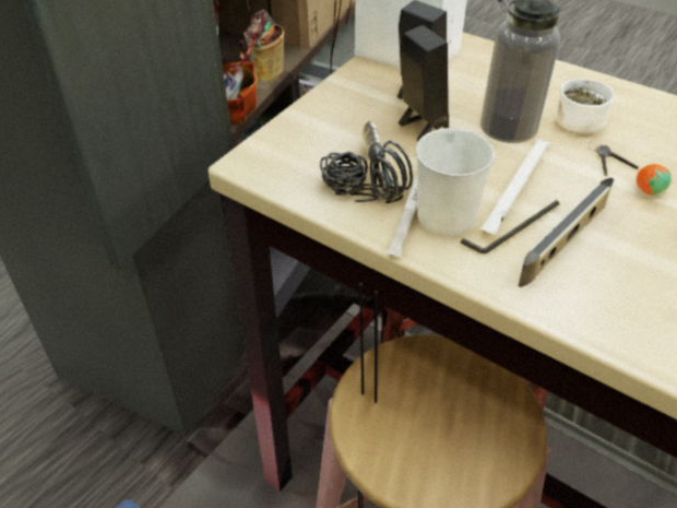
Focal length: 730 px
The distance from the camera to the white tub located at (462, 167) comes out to 102.8 cm.
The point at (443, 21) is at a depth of 113.3 cm.
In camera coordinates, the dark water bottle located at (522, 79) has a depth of 107.8 cm.
